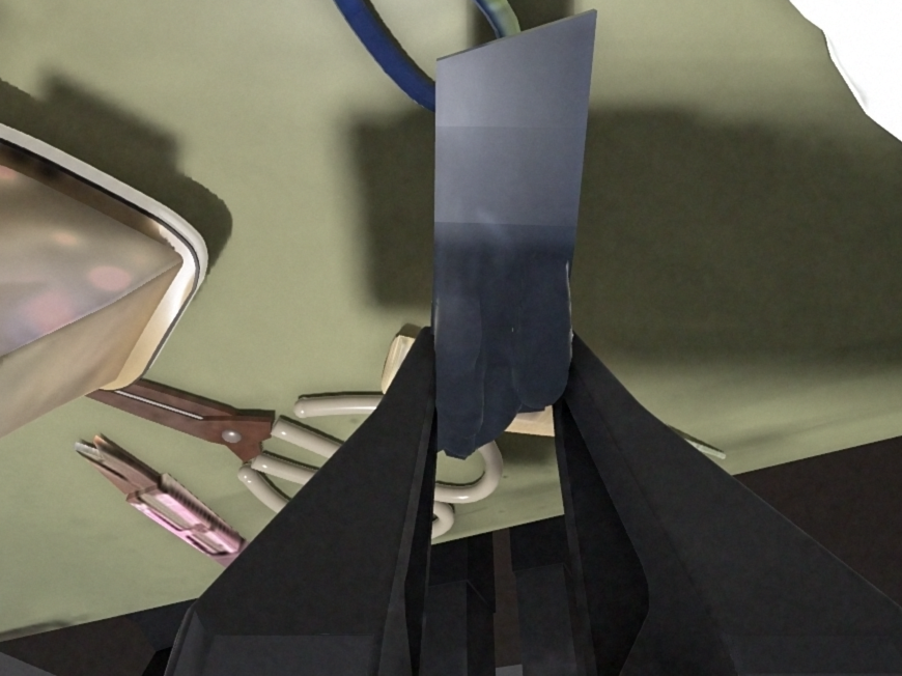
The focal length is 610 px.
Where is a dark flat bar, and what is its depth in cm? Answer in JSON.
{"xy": [494, 213], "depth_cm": 10.5}
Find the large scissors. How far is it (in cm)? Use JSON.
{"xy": [227, 421], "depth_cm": 24.6}
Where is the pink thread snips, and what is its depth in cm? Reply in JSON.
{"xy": [135, 478], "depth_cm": 27.5}
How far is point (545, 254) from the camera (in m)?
0.109
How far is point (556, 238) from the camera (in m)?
0.108
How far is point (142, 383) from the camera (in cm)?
23.7
